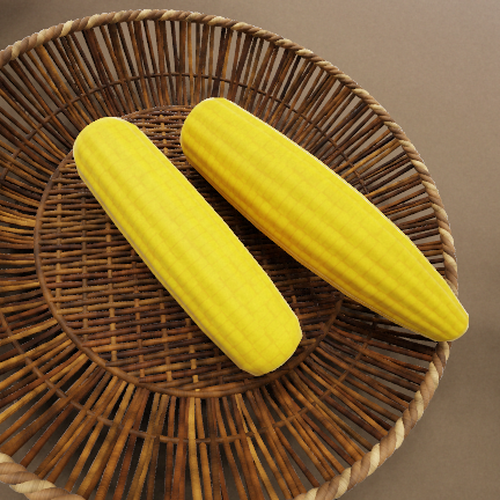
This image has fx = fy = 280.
Question: What distance is there between the yellow corn cob seen at (211, 134) and the brown wicker basket seen at (89, 269) (centimetres)? Roughly is fine.
Answer: About 10 cm, straight-line.

Question: What's the yellow corn cob seen at (211, 134)'s width (centimetres)? Roughly is fine.
Answer: 4 cm, roughly.

Question: How long does the yellow corn cob seen at (211, 134) measure from end to end (centimetres)? Roughly is fine.
Answer: I'd put the yellow corn cob seen at (211, 134) at 17 cm.

